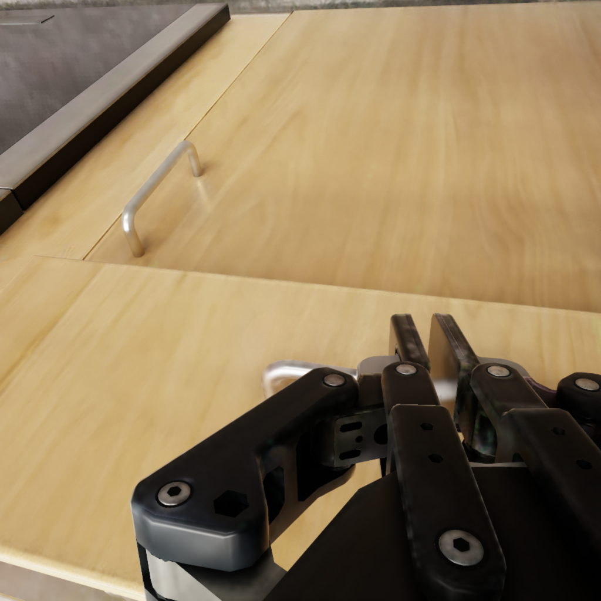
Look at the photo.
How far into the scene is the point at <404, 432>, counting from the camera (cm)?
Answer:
9.1cm.
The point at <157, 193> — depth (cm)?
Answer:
38.8cm.
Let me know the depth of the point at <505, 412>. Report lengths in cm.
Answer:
10.3cm.
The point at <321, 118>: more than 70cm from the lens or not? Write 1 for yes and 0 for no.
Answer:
0
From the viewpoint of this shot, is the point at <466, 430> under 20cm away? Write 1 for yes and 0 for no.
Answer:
1
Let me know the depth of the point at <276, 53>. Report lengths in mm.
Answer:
586mm.
